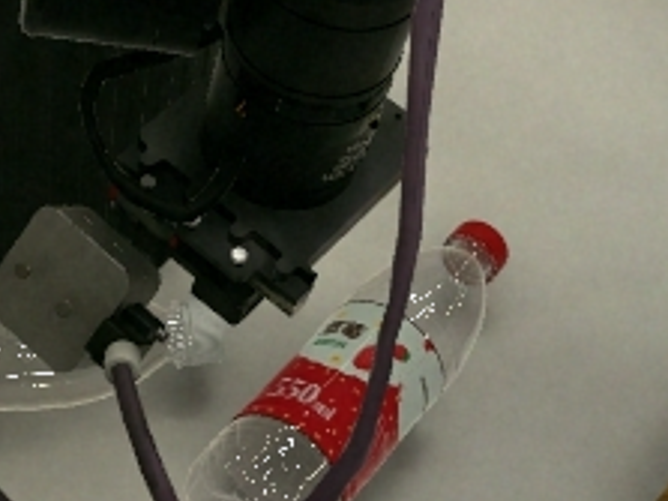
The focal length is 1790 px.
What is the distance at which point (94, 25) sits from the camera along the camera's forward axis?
1.736 feet

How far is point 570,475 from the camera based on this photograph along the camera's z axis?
2.827ft

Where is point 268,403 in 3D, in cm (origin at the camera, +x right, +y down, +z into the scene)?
(-2.9, 6.7, 79.4)

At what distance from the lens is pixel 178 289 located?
0.924 m

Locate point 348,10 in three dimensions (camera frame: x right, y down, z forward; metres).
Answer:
(0.004, -0.070, 0.522)

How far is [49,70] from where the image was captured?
31.16 inches

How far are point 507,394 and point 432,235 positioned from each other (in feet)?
0.386

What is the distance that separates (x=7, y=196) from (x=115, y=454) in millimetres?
132

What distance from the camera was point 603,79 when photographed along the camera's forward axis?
3.606 ft

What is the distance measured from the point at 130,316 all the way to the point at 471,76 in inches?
21.72

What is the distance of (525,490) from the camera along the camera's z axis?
851mm

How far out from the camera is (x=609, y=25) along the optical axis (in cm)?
114.3

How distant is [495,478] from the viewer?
855mm

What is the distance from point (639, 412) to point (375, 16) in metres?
0.422

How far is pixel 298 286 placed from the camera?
0.594 metres

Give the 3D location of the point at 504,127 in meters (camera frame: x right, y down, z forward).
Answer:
(0.100, -0.072, 1.053)
